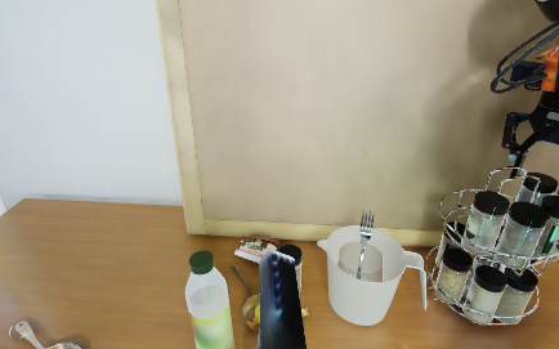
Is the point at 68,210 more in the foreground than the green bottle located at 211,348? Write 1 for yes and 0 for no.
0

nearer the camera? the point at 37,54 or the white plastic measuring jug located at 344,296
The white plastic measuring jug located at 344,296

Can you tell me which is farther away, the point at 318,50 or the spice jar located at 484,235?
The point at 318,50

